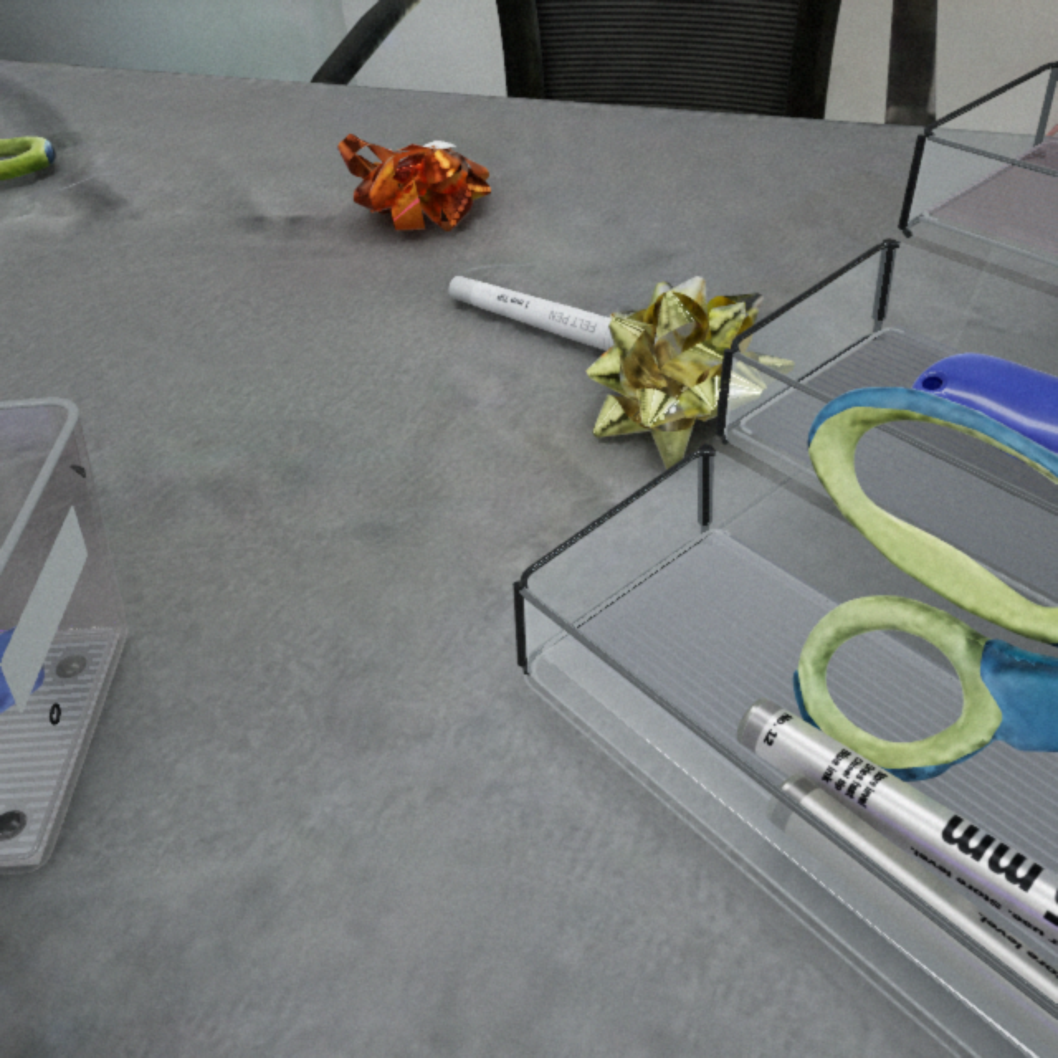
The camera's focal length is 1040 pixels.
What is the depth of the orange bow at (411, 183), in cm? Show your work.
Actual span ≈ 6.0 cm
Endpoints: (362, 180), (490, 190)
Span in the image = sqrt((490 - 362)^2 + (190 - 180)^2) = 128 px
Distance = focal length * actual span / span in the image = 1040 * 6.0 / 128 = 48.8 cm
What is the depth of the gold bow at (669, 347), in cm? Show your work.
Actual span ≈ 5.5 cm
Endpoints: (635, 432), (699, 277)
Span in the image = sqrt((699 - 635)^2 + (432 - 277)^2) = 168 px
Distance = focal length * actual span / span in the image = 1040 * 5.5 / 168 = 34.0 cm
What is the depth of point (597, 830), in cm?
24.9
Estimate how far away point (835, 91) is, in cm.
167.8
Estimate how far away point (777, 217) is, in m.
0.472
